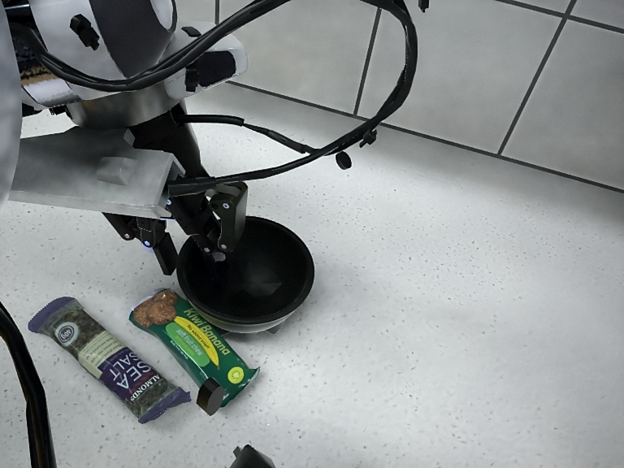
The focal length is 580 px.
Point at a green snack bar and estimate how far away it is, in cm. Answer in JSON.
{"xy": [161, 310], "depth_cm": 52.7}
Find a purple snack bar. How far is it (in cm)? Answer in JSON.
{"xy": [85, 333], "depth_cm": 50.4}
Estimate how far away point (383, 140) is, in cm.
78.0
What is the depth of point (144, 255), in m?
0.593
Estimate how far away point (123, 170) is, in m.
0.342
